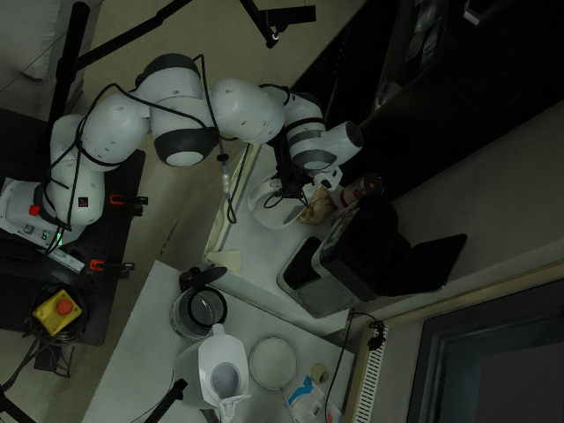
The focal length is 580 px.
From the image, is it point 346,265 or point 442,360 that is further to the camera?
point 442,360

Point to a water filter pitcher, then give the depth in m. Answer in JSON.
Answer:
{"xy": [183, 364], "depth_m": 1.614}

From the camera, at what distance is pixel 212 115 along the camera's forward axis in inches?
42.27

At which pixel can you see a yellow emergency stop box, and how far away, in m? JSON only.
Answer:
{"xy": [63, 306], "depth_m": 1.444}

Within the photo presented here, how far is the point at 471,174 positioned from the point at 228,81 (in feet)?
3.074

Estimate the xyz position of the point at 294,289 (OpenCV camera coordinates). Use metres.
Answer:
(0.039, 0.238, 1.778)

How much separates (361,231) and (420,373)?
43.7 centimetres

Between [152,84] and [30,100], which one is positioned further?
[30,100]

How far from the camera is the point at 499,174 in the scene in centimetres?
161.0

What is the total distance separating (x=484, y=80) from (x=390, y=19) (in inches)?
40.89

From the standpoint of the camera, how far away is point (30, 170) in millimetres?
1618

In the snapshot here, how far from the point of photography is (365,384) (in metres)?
1.829

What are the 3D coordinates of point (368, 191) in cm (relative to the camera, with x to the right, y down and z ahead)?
(28.8, -6.6, 193.2)

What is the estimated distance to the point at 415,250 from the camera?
1614 mm

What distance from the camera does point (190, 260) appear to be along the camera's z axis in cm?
190.7

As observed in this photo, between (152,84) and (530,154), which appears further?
(530,154)

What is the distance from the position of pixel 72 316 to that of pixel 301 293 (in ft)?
2.156

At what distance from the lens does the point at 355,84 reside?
2326 millimetres

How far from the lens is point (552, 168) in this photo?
1.416 m

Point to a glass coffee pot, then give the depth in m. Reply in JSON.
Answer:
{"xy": [189, 325], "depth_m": 1.654}
